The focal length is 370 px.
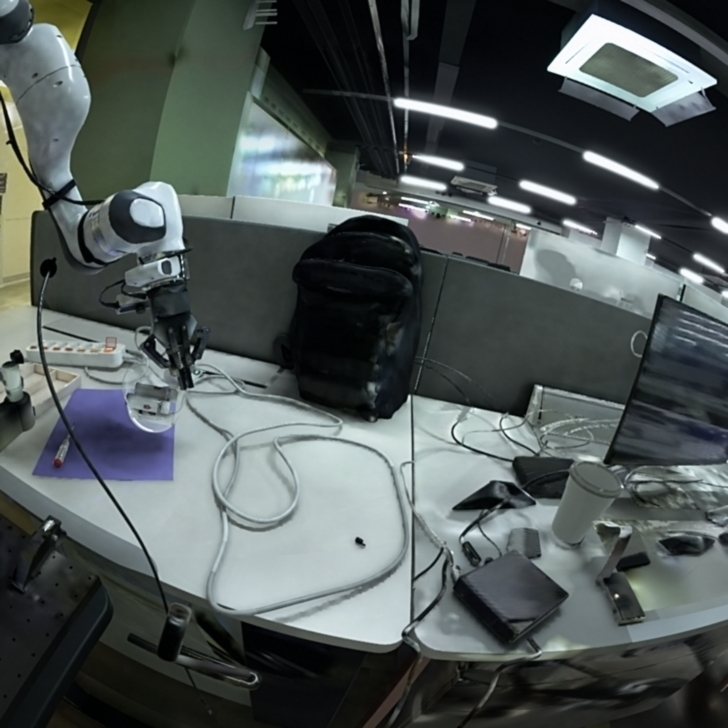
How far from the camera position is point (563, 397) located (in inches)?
39.52

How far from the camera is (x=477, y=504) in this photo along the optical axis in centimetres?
61.0

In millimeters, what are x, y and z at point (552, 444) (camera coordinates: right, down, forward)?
(506, 217, 901)

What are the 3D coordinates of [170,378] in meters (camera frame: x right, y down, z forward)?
(-0.342, 0.026, 0.600)

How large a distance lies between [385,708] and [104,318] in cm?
141.6

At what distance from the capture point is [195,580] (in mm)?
374

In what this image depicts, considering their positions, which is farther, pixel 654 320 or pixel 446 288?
pixel 446 288

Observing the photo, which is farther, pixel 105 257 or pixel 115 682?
pixel 115 682

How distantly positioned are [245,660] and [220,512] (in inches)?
11.29

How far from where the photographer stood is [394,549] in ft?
1.637

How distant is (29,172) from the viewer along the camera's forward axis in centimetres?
33.8

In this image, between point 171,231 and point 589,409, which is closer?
point 171,231

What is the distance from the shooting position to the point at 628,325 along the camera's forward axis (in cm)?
92.4

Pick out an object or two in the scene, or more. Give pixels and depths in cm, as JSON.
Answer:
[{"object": "black backpack", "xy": [362, 276], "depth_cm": 76.7}, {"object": "drink cup", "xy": [574, 508], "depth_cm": 51.0}, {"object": "computer monitor", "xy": [670, 408], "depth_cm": 62.2}]

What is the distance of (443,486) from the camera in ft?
2.190

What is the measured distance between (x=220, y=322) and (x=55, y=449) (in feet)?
2.068

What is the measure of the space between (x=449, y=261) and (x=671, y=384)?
62.3 cm

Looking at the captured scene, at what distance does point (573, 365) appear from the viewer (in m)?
0.986
